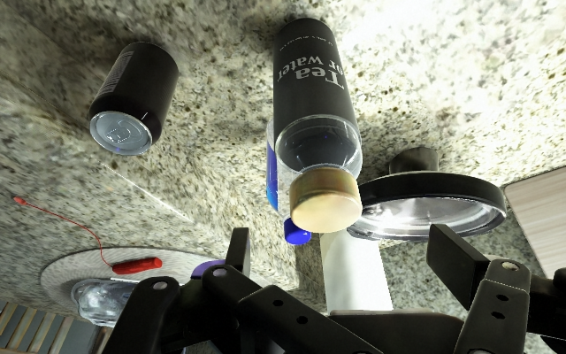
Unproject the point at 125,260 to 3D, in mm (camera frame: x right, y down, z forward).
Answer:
(-242, 128, 498)

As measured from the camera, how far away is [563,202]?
0.528 metres

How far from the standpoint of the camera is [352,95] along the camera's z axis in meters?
0.425

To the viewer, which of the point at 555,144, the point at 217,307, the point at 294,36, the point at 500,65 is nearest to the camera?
the point at 217,307

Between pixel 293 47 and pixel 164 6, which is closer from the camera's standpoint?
pixel 293 47

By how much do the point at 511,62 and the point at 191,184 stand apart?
1.446ft

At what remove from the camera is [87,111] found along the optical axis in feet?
1.193

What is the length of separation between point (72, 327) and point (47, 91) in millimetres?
1331

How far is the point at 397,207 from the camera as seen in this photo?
558 mm

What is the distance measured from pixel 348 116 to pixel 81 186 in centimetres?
30.8

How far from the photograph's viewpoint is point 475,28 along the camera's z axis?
0.361 metres

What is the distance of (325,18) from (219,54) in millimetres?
126

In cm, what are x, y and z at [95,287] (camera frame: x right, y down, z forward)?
(-30.7, 18.0, 53.1)

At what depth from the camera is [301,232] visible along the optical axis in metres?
0.339

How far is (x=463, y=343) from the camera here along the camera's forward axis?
73 millimetres

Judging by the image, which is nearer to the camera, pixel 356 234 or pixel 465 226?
pixel 465 226

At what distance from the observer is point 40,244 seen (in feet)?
1.530
